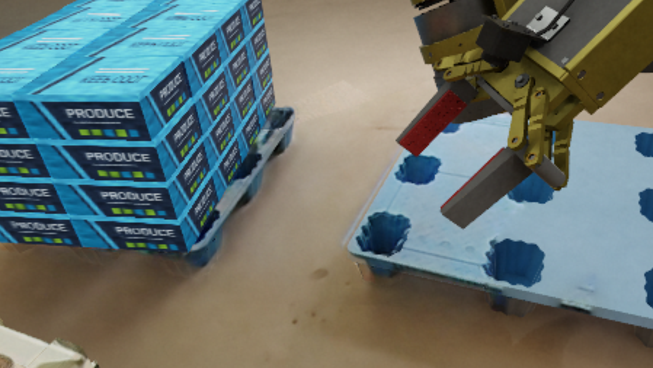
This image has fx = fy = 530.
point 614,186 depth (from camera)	6.3 feet
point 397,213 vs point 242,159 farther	point 242,159
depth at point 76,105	5.0 feet
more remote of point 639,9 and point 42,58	point 42,58
